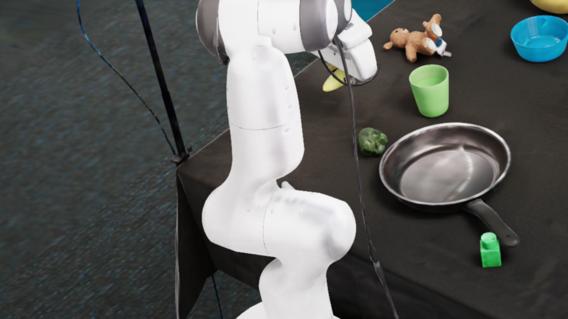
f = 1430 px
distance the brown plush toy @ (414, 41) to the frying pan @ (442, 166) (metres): 0.38
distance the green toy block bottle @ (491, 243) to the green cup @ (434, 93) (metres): 0.43
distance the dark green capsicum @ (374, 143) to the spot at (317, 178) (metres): 0.13
